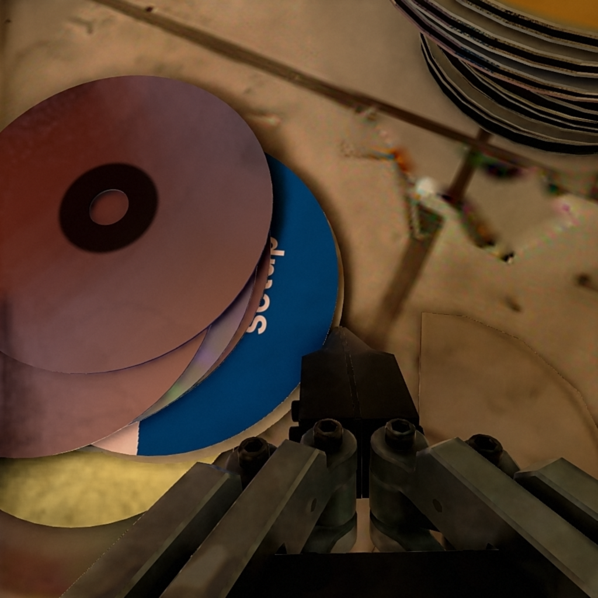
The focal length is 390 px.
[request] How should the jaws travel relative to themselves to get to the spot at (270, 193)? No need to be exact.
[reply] The TCP reaches the spot at (270, 193) after a tool-frame translation of 3 cm to the left, 5 cm up and 2 cm forward.
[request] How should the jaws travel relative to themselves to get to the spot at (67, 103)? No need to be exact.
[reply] The TCP reaches the spot at (67, 103) after a tool-frame translation of 11 cm to the left, 8 cm up and 4 cm forward.
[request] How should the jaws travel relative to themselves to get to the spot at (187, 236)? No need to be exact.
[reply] The TCP reaches the spot at (187, 236) after a tool-frame translation of 5 cm to the left, 3 cm up and 1 cm forward.
